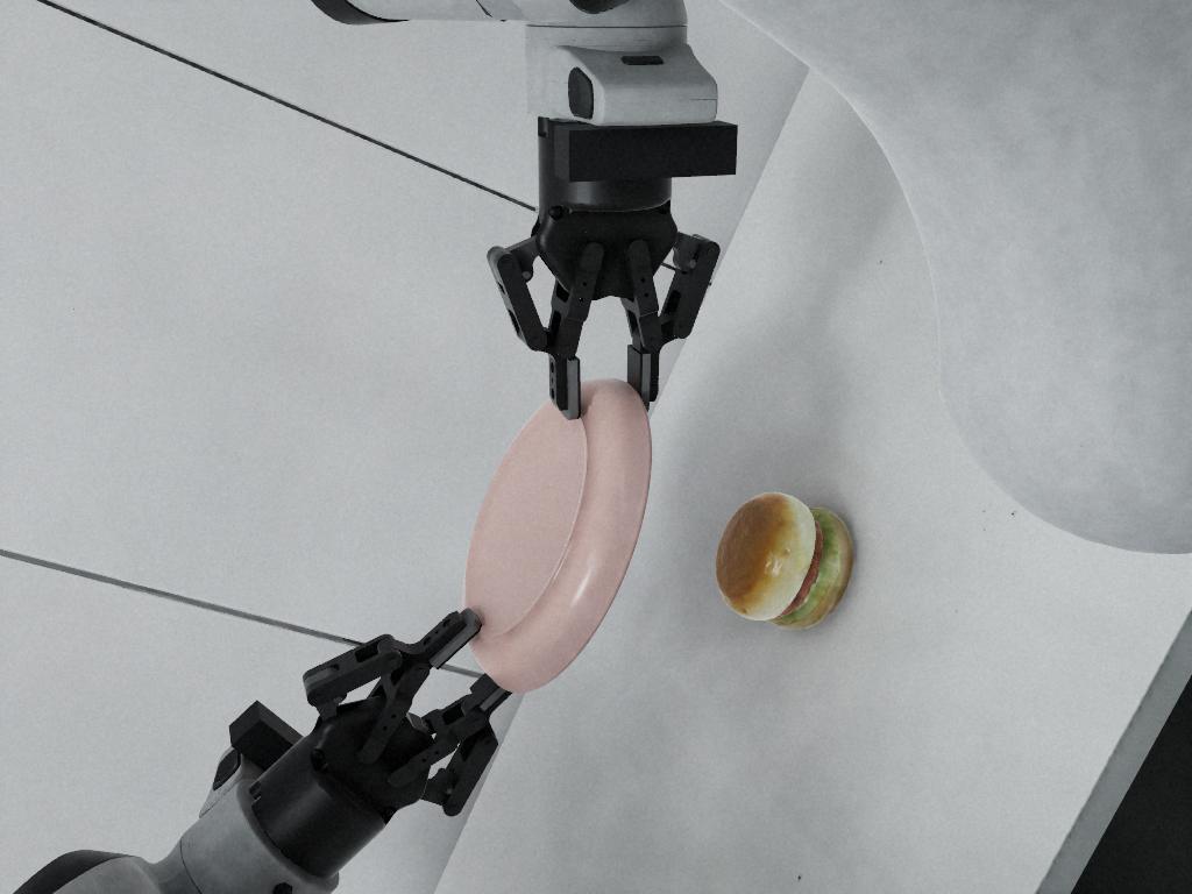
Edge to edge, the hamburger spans 8.9 cm.
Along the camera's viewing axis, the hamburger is 81.1 cm out.
